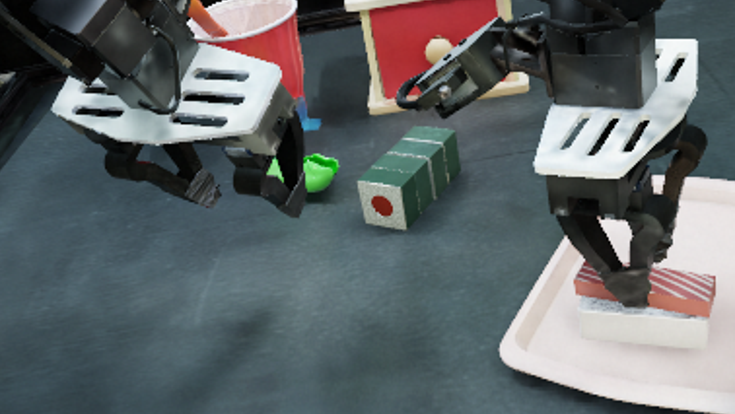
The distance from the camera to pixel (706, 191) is 61.2 centimetres.
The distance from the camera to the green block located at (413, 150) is 68.8 centimetres.
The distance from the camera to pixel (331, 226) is 69.1 centimetres.
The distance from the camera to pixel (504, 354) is 50.7 centimetres.
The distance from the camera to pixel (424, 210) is 68.3 centimetres.
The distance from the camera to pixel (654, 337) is 49.9 centimetres.
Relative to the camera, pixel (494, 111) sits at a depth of 80.4 centimetres.
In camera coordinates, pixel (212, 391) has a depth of 55.1 centimetres.
